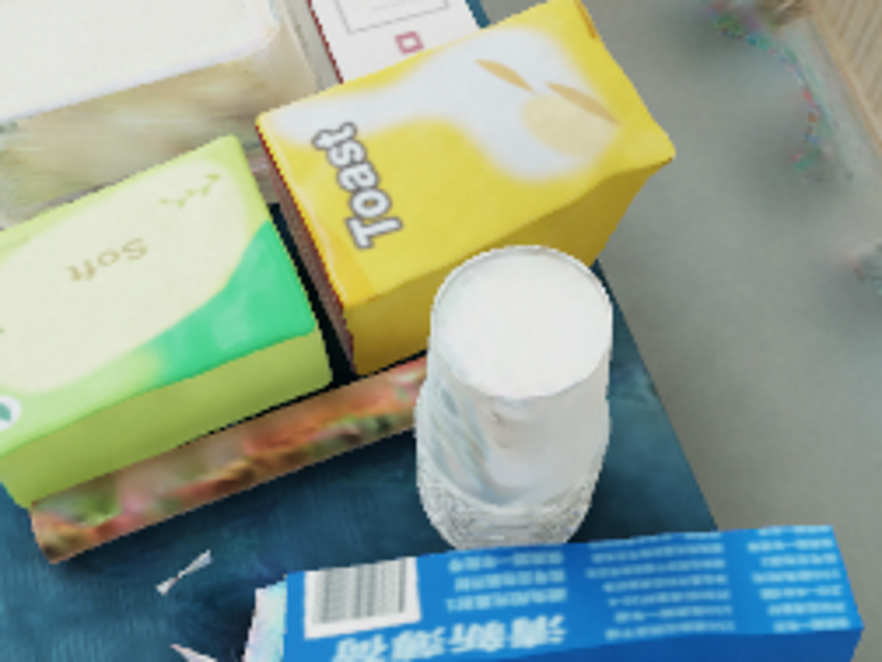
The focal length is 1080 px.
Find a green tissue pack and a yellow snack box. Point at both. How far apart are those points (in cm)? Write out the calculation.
Green tissue pack: pixel (54, 341), depth ≈ 39.7 cm
Yellow snack box: pixel (383, 187), depth ≈ 43.1 cm
Gap across the image ≈ 13.3 cm
Depth gap = 43.1 - 39.7 = 3.4 cm
Straight-line distance = √(gap across the image² + depth gap²) = √(13.3² + 3.4²) = 13.7 cm
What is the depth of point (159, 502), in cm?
42.3
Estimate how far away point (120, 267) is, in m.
0.410
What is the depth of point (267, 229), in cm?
41.5
